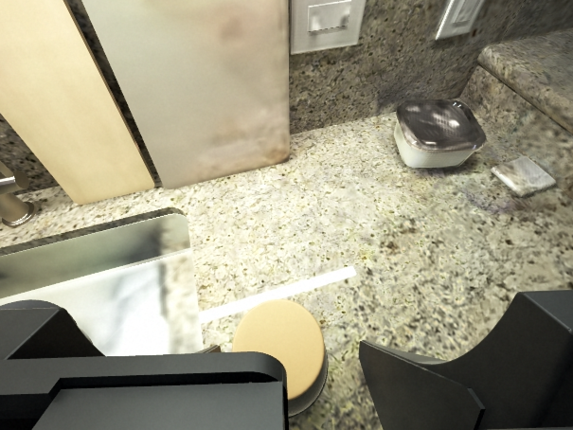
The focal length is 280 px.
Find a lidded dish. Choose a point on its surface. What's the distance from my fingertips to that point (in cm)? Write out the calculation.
Where the fingertips would meet: at (290, 349), depth ≈ 14.9 cm
Lidded dish: at (434, 143), depth ≈ 47.0 cm
Forward = object depth - fingertip depth = 47.0 - 14.9 = 32.1 cm
Right of the fingertips ≈ 25.0 cm
Down from the fingertips ≈ -17.7 cm
Total distance = √(forward² + right² + down²) = √(32.1² + 25.0² + (-17.7)²) = 44.4 cm
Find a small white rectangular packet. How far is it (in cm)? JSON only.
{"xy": [525, 176], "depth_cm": 49.9}
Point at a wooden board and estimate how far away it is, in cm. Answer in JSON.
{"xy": [60, 122], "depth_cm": 39.3}
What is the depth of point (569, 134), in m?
0.463
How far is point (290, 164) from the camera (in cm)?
54.2
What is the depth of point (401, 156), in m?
0.539
